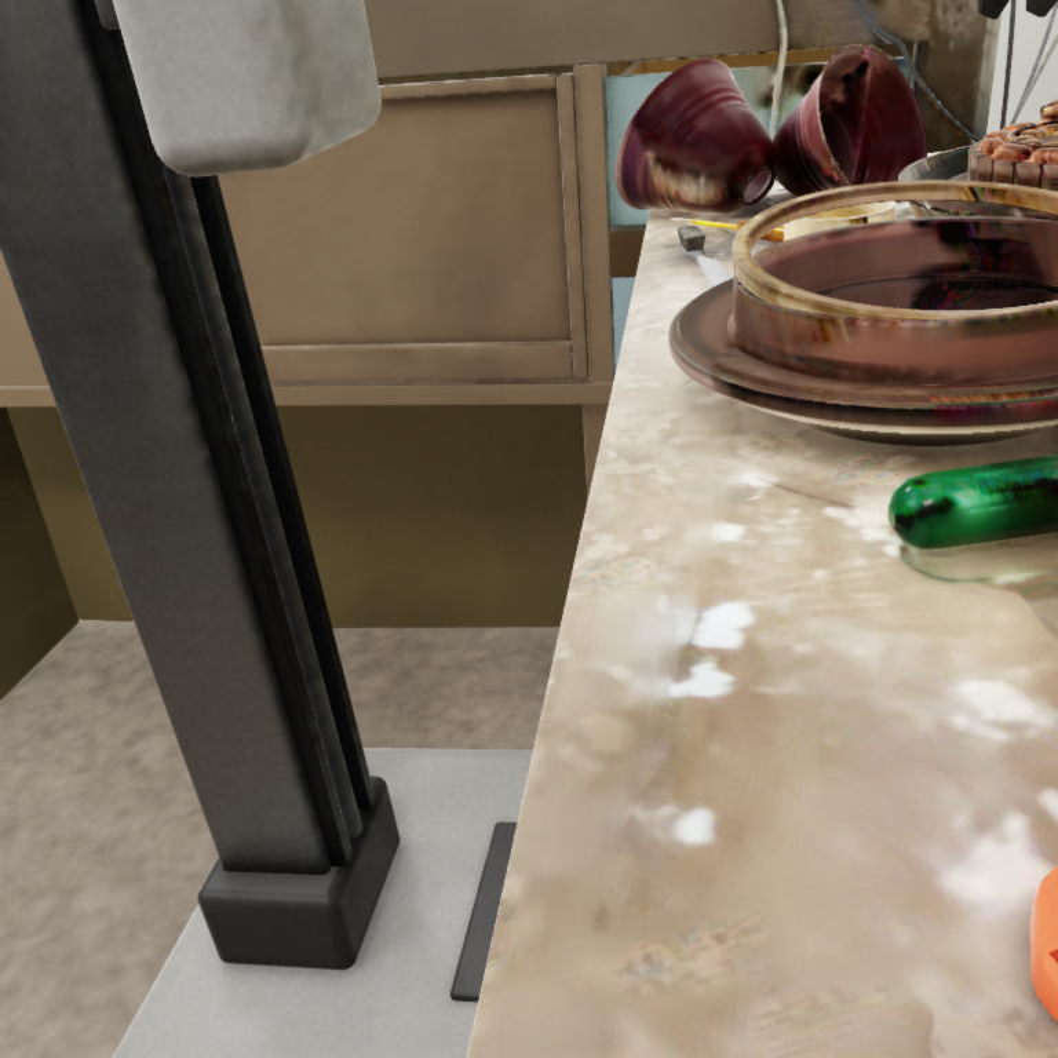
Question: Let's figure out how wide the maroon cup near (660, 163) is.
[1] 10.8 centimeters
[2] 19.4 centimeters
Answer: [1]

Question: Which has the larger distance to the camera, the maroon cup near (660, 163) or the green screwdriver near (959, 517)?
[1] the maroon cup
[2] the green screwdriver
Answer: [1]

